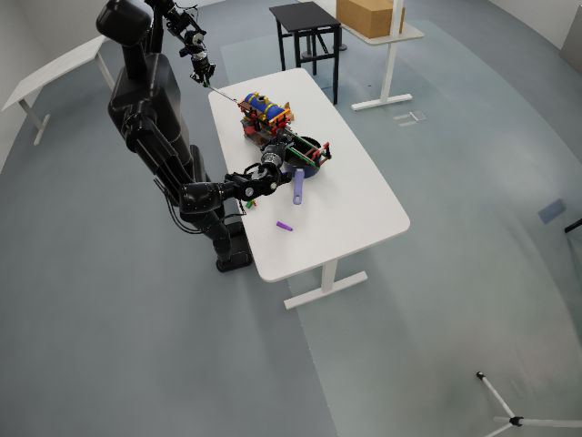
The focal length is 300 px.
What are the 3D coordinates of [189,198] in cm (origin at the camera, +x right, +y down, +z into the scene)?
(-26.1, -5.0, 73.5)

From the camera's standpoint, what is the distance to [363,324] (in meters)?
1.596

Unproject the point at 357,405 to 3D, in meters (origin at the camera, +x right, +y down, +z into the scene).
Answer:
(0.361, 1.011, 1.361)

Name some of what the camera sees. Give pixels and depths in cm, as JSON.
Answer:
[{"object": "tank", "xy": [260, 103], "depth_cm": 111.2}, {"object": "black table", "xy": [302, 11], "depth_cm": 205.1}, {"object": "lamp stand", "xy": [511, 422], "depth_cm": 92.6}]

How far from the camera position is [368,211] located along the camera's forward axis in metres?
1.106

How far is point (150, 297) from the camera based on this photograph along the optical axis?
1.761 meters

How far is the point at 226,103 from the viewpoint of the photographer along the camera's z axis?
4.977 ft

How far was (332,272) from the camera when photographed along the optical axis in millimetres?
1392

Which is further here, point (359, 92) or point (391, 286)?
point (359, 92)

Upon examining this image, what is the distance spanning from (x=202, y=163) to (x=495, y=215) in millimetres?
2037

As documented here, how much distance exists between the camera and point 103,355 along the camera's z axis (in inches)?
61.27

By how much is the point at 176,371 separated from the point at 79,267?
118.2 centimetres

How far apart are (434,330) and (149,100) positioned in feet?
5.854

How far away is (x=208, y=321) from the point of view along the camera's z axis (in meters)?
1.665

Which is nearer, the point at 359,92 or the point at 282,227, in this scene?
the point at 282,227

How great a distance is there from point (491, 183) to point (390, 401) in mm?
1804

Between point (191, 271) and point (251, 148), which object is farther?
point (191, 271)

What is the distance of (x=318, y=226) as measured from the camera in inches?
42.92
